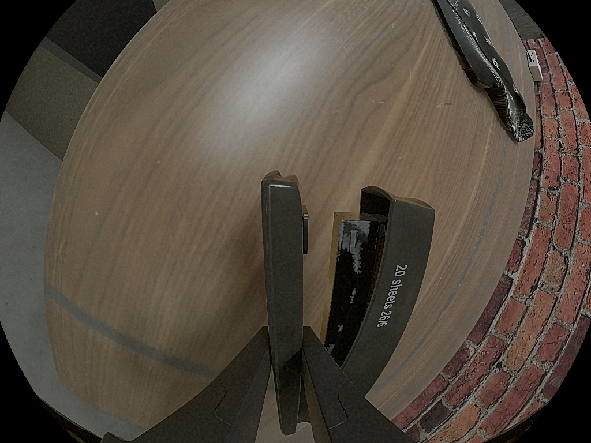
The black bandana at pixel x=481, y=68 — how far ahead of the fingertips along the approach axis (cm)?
17.3cm.
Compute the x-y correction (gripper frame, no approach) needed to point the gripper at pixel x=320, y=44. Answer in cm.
Right by 2.3cm / up by 15.8cm.
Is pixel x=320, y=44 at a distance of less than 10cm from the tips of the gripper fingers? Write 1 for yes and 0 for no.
0
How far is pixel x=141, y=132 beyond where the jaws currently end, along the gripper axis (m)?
0.063m.
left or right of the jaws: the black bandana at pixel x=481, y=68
Right.
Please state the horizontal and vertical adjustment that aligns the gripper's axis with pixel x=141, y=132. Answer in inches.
Left by 4.0in / up by 3.6in.
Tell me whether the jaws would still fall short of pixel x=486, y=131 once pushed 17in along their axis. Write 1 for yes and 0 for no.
0
